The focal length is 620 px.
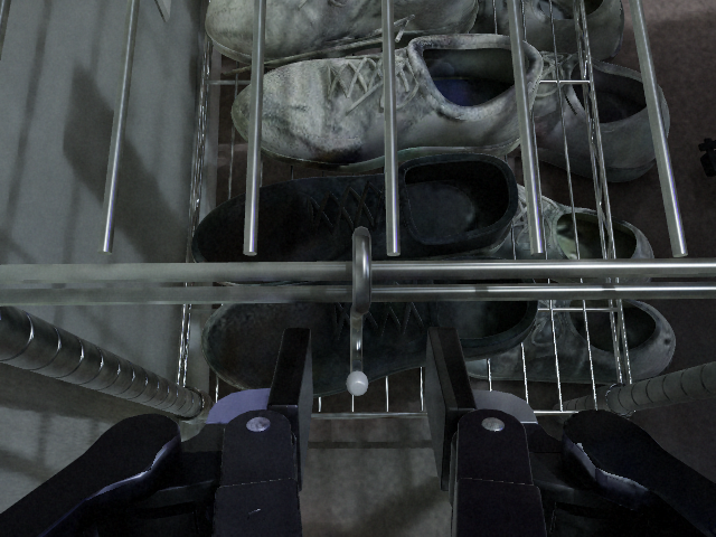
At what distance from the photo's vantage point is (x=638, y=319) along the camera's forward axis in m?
0.695

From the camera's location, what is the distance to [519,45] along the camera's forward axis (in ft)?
0.475

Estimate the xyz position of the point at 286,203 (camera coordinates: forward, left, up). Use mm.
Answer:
(531, 60, 56)

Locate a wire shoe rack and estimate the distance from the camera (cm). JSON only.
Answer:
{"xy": [25, 346], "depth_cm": 24.7}

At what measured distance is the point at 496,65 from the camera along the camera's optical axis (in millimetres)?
582

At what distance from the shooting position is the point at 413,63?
0.528 meters

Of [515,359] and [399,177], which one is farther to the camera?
[515,359]

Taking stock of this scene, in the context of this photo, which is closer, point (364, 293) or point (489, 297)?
point (364, 293)

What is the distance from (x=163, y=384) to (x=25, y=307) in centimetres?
12.4

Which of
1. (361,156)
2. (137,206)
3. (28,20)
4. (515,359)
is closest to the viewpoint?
(28,20)

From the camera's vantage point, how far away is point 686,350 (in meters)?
0.715

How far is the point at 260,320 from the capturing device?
506mm

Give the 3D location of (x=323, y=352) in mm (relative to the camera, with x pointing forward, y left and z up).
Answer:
(495, 27, -67)

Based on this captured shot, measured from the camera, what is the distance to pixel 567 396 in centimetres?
69.8

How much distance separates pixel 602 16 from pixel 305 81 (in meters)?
0.399

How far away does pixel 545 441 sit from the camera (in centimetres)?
11.9

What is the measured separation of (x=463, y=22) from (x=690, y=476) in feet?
1.971

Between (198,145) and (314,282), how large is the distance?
20.1 centimetres
